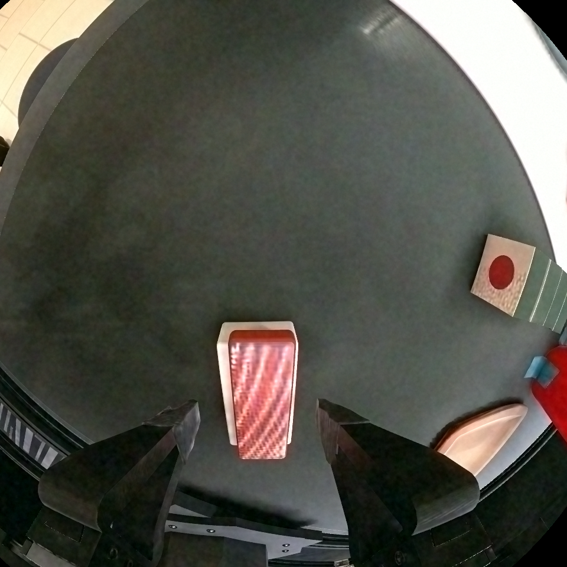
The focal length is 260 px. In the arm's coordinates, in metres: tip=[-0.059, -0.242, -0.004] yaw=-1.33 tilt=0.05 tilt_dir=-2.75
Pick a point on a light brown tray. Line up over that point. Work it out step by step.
Light brown tray: at (469, 446)
Going straight down, the gripper lands at: (256, 400)
Gap right in the picture ~ 0.220 m
Gap up in the picture ~ -0.129 m
Picture right, in the arm's axes = (cos(yaw), sin(yaw)) = (cos(-1.33), sin(-1.33)) = (0.238, -0.971)
Picture up, in the arm's axes = (-sin(yaw), cos(yaw)) = (0.971, 0.238)
Move = gap right * picture right + gap up * picture up = 0.220 * (0.238, -0.971) + (-0.129) * (0.971, 0.238) = (-0.073, -0.244) m
Goal = tip + move = (-0.059, -0.242) + (-0.073, -0.244) = (-0.132, -0.486) m
Length of the move = sqrt((-0.073)**2 + (-0.244)**2) = 0.255 m
Lined up to begin with (within 0.02 m)? 0.255 >= 0.02, so no
